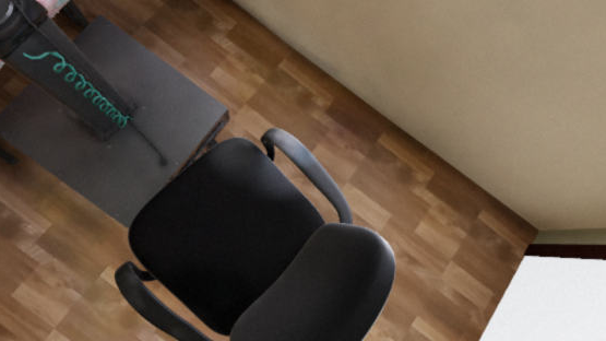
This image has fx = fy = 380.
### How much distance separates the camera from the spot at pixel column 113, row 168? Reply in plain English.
Maybe 1.38 m.

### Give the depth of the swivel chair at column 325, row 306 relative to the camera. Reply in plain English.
Roughly 0.78 m from the viewpoint.

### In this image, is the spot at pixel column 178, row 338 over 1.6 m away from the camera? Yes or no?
no

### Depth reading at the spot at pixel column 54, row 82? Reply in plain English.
1.00 m, roughly.

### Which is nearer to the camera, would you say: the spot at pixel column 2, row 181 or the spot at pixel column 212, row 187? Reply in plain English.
I'd say the spot at pixel column 212, row 187.

